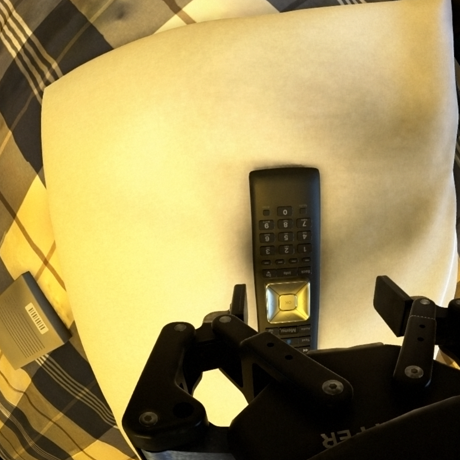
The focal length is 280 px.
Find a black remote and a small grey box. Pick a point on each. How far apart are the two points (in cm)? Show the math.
Black remote: pixel (287, 293), depth ≈ 20.1 cm
Small grey box: pixel (35, 334), depth ≈ 27.5 cm
Offset across the image ≈ 33.9 cm
Depth offset = 27.5 - 20.1 = 7.4 cm
Distance = √(offset across the image² + depth offset²) = √(33.9² + 7.4²) = 34.7 cm
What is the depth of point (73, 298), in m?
0.242
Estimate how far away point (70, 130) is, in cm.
20.5
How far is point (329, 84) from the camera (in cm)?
19.4
